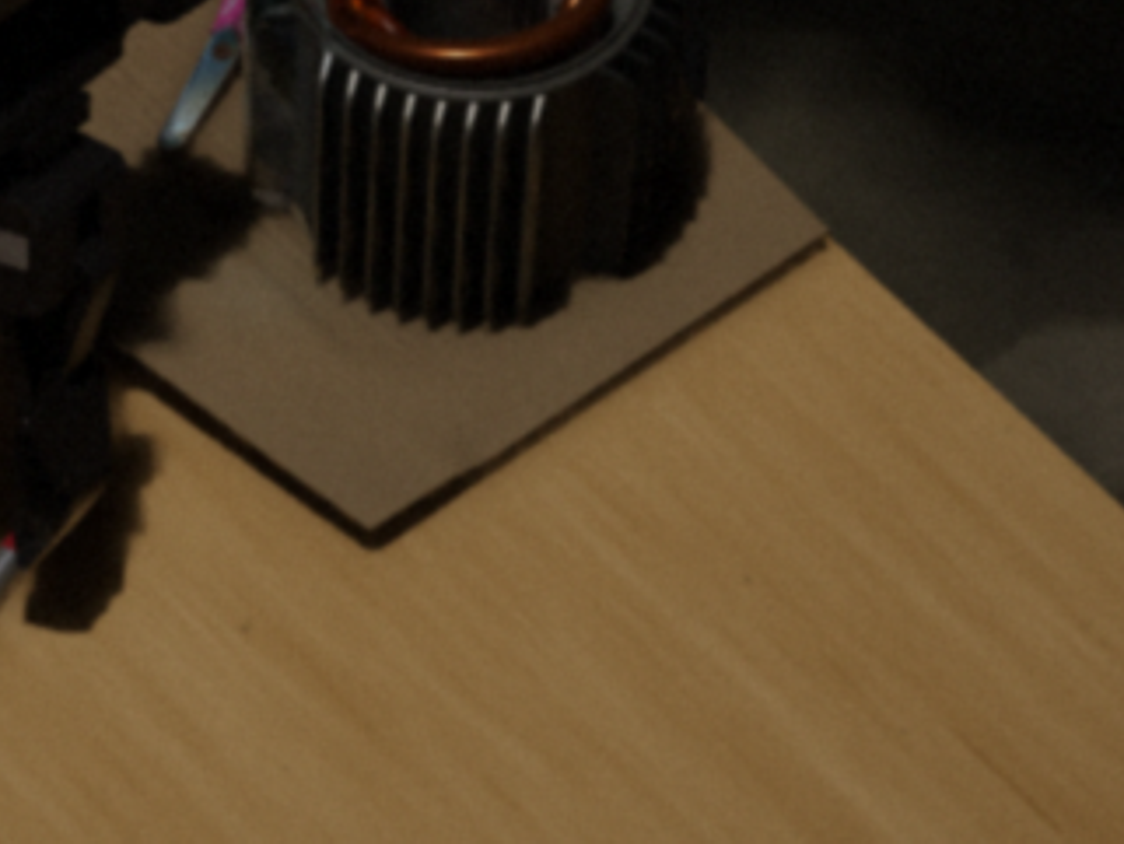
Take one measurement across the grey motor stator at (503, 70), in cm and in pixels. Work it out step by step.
Physical size ≈ 16.6 cm
Endpoints: (242, 70), (682, 70)
Size in pixels = 682 − 242 = 440 px
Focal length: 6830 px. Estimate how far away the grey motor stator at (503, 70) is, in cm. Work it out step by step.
Distance = focal length × physical size / size in pixels = 6830 × 16.6 / 440 = 257.7 cm
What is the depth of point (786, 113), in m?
3.676
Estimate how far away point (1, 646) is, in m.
2.531
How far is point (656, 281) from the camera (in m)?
2.632
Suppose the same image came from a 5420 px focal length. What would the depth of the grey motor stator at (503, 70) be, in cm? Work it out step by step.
Distance = focal length × physical size / size in pixels = 5420 × 16.6 / 440 = 204.5 cm
